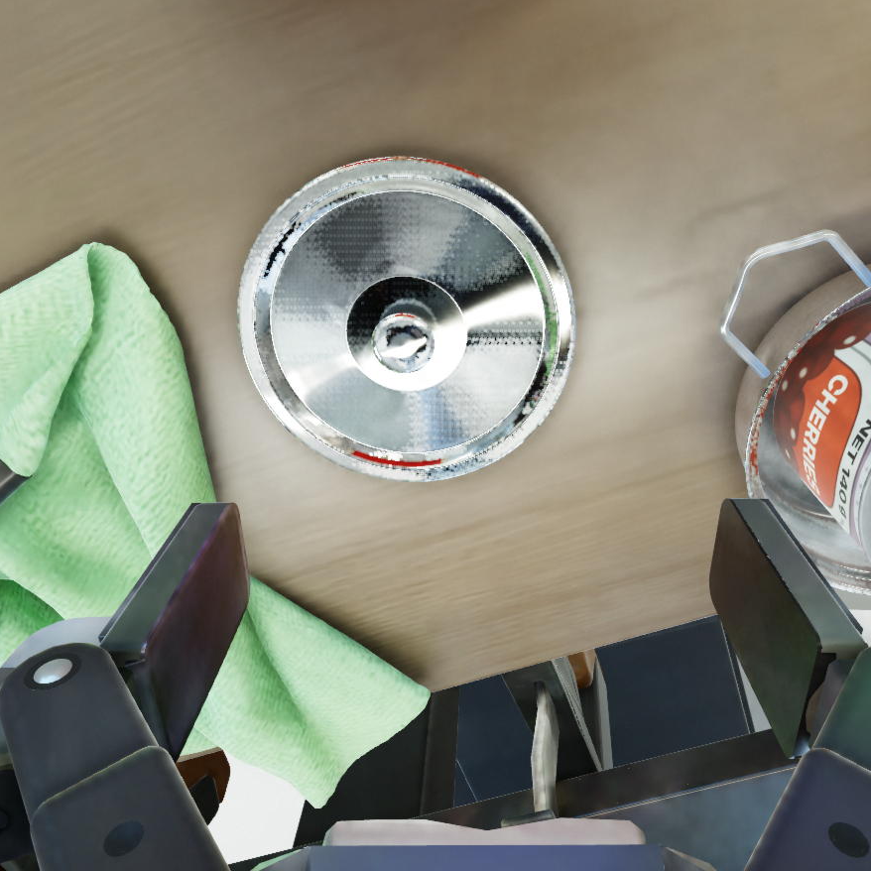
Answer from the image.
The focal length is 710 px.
Judging by the image, how wide do you think the steel pot lid at (x=431, y=301) is? In inches, please. Use a full sentence.
Answer:
In reality, the steel pot lid at (x=431, y=301) is 3.8 in wide.
